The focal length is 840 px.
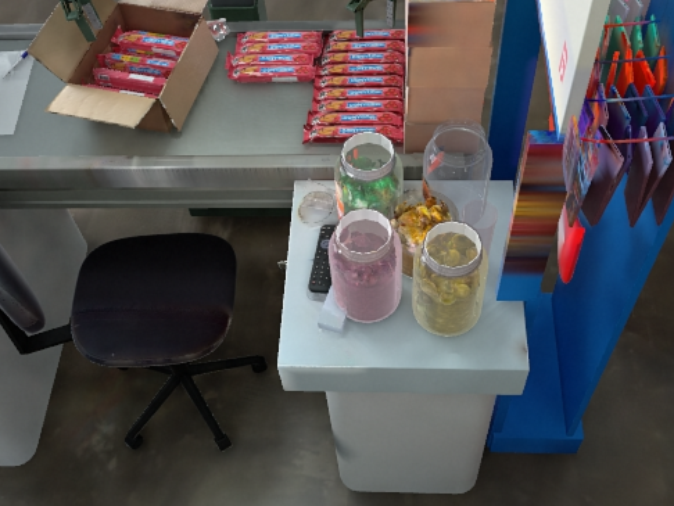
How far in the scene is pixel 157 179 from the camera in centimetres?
205.6

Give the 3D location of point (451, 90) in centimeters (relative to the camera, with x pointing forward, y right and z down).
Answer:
(183.5, 25.0, -35.5)

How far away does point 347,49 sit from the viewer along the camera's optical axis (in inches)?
86.60

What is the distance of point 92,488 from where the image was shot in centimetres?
255.1

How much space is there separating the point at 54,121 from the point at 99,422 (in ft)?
3.33

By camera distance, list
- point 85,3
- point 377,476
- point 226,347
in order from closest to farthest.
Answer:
point 85,3
point 377,476
point 226,347

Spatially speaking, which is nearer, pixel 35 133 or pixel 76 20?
pixel 76 20

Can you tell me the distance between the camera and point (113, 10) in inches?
86.18

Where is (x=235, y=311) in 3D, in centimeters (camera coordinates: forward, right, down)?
(286.4, -34.7, 19.8)

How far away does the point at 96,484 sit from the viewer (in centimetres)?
255.8

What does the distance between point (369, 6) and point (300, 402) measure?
1.88 metres

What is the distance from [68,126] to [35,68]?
0.829 feet

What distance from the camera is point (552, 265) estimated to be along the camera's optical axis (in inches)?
113.73

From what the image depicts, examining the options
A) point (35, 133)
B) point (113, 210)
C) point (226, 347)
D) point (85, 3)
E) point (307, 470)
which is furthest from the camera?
point (113, 210)

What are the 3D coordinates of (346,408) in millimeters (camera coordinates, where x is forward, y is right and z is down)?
(1985, 21, 366)

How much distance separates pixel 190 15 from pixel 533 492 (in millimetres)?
1651

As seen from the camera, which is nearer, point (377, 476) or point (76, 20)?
point (76, 20)

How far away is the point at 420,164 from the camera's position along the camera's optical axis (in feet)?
6.48

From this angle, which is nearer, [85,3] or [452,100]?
[452,100]

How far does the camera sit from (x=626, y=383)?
2634 mm

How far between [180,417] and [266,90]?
3.627ft

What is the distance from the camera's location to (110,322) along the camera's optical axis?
216.3cm

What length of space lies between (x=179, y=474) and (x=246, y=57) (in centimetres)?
126.2
